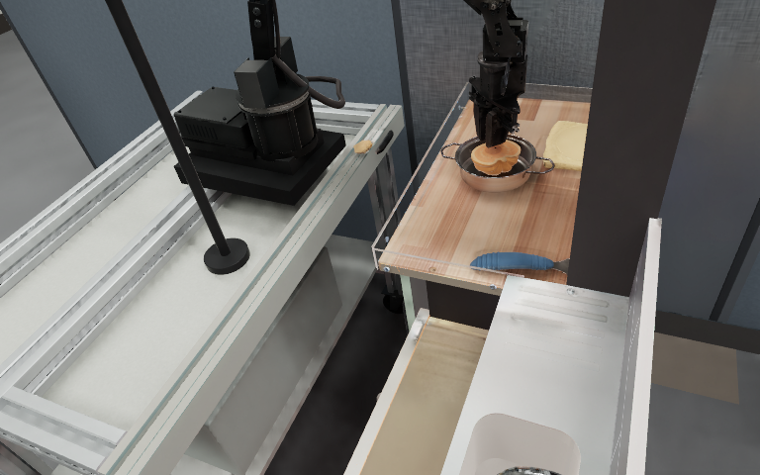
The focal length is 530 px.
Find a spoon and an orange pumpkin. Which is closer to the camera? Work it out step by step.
Spoon: pixel (514, 257), depth: about 54.8 cm
Orange pumpkin: pixel (487, 162), depth: about 65.3 cm
Depths: 54.8 < 65.3
Closer: spoon
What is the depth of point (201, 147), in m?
0.76
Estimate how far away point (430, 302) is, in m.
0.61
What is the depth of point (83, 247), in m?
0.77
